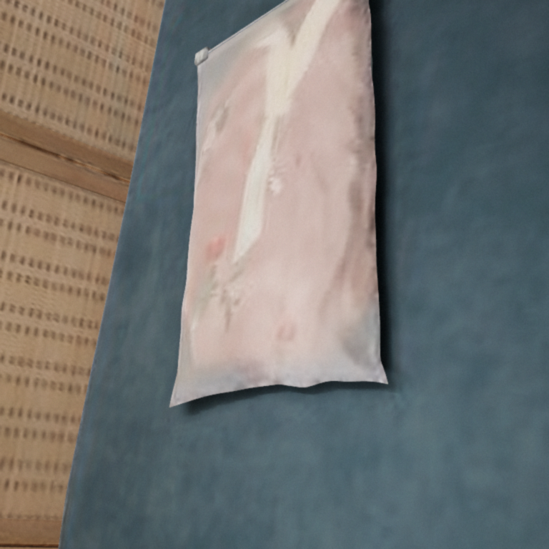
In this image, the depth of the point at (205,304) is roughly 0.49 m.
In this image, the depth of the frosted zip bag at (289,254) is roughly 0.44 m.
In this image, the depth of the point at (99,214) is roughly 1.00 m.
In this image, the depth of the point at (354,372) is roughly 0.39 m.
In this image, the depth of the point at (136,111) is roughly 1.05 m.
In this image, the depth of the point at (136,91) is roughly 1.05 m.
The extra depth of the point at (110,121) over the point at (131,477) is 0.48 m.
